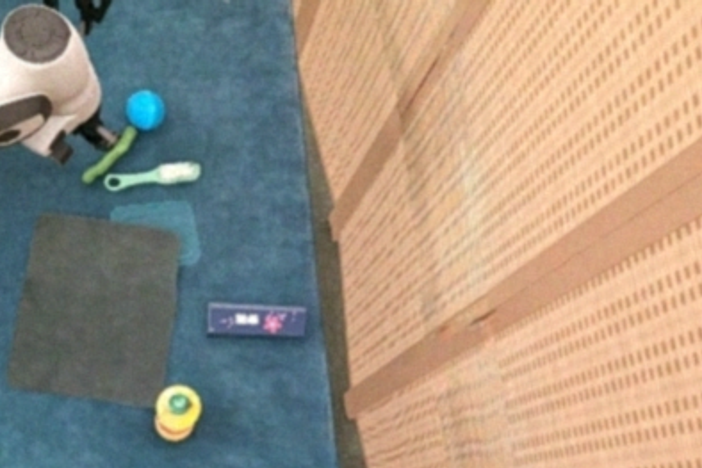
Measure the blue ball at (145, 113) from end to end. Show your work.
True size ≈ 6.2 cm
Endpoints: (145, 91), (145, 129)
Apparent size = 129 - 91 = 38 px
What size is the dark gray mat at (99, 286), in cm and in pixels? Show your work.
True size ≈ 29.5 cm
Endpoints: (82, 398), (110, 220)
Apparent size = √((110 - 82)² + (398 - 220)²) = 180 px
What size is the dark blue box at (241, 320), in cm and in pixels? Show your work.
True size ≈ 16.3 cm
Endpoints: (207, 319), (306, 324)
Apparent size = √((306 - 207)² + (324 - 319)²) = 99 px
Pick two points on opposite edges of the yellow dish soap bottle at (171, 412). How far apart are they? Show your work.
True size ≈ 5.8 cm
Endpoints: (156, 412), (199, 412)
Apparent size = 199 - 156 = 43 px
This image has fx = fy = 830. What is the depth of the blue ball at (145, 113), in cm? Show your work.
Distance from the camera = focal length · true size / apparent size = 830 · 6.2 / 38 = 135.4 cm
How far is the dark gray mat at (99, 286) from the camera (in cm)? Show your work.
Distance from the camera = focal length · true size / apparent size = 830 · 29.5 / 180 = 136.0 cm
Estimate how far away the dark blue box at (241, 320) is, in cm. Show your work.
Distance from the camera = focal length · true size / apparent size = 830 · 16.3 / 99 = 136.7 cm
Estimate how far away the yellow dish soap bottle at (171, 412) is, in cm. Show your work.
Distance from the camera = focal length · true size / apparent size = 830 · 5.8 / 43 = 112.0 cm
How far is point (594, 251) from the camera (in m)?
0.966
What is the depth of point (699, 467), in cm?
82.6
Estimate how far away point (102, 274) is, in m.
1.349
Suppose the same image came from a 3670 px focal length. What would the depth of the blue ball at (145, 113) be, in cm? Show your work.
Distance from the camera = focal length · true size / apparent size = 3670 · 6.2 / 38 = 598.8 cm
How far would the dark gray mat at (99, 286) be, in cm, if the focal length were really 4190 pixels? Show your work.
Distance from the camera = focal length · true size / apparent size = 4190 · 29.5 / 180 = 686.7 cm
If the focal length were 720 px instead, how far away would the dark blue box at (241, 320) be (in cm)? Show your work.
Distance from the camera = focal length · true size / apparent size = 720 · 16.3 / 99 = 118.5 cm
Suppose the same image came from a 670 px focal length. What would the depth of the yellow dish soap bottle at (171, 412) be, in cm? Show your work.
Distance from the camera = focal length · true size / apparent size = 670 · 5.8 / 43 = 90.4 cm
